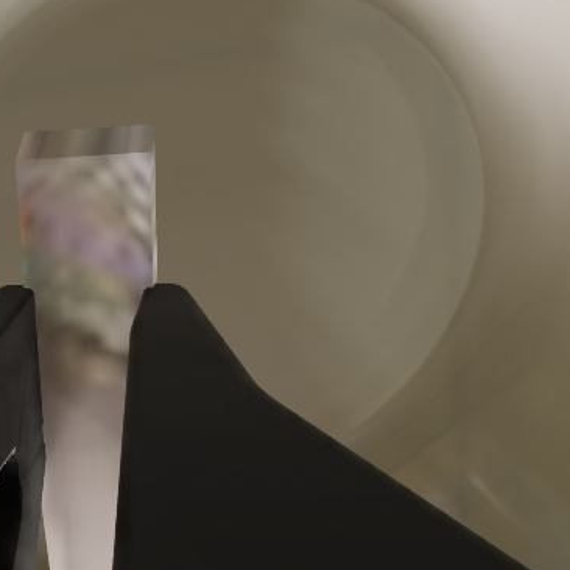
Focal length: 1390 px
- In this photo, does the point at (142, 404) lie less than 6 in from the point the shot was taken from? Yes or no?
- Yes.
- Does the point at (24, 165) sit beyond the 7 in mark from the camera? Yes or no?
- No.
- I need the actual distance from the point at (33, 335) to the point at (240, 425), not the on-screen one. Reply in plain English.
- I get 1.6 in.
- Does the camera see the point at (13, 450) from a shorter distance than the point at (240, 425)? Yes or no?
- No.
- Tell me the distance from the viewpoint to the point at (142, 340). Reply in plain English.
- It's roughly 3.5 in from the lens.
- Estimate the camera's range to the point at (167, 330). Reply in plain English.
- 3.6 in, roughly.
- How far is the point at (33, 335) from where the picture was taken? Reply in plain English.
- Looks like 4.2 in.
